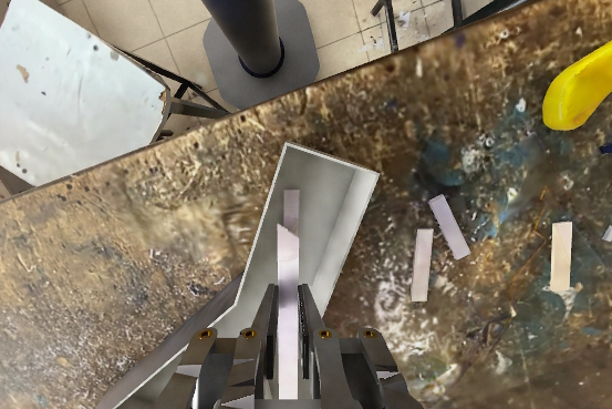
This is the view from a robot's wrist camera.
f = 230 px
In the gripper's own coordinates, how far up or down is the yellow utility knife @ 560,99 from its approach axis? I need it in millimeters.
up 154 mm

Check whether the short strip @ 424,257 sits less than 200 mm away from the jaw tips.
yep

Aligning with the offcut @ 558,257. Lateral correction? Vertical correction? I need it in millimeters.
right 265 mm and up 15 mm

